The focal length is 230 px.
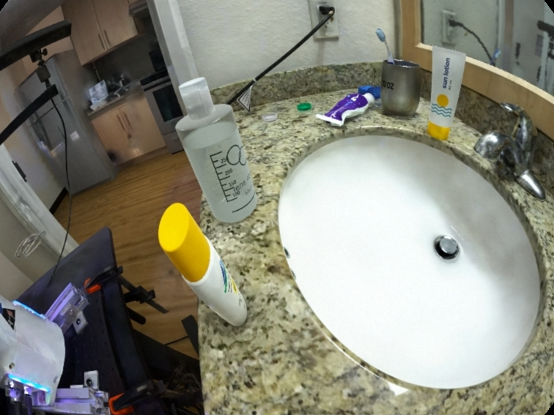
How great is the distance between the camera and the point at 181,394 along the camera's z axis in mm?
254

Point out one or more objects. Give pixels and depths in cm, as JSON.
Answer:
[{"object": "clear plastic bottle", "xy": [212, 132], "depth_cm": 19.2}, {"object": "faucet", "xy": [508, 156], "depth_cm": 21.5}, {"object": "grey metal cup", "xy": [401, 88], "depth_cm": 35.8}]

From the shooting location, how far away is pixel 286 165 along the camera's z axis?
1.118 feet

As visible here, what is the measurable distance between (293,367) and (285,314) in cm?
4.7

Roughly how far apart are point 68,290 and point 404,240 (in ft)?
2.101

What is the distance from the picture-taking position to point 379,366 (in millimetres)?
186

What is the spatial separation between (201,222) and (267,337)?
16.7 centimetres

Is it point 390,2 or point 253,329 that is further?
point 390,2

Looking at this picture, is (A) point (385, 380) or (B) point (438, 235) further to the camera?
(B) point (438, 235)

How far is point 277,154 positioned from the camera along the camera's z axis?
366 millimetres

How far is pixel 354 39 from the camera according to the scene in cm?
48.2

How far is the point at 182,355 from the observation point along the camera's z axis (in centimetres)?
56.0

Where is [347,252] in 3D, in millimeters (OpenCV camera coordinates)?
(109, 70, 345)

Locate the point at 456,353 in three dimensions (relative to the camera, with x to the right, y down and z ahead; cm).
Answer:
(21.9, 17.8, 18.5)

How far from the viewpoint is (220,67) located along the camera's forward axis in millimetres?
484

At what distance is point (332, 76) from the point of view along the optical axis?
53.1 cm

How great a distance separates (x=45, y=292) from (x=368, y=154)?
2.825ft

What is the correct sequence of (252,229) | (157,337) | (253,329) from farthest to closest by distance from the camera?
(157,337) → (252,229) → (253,329)
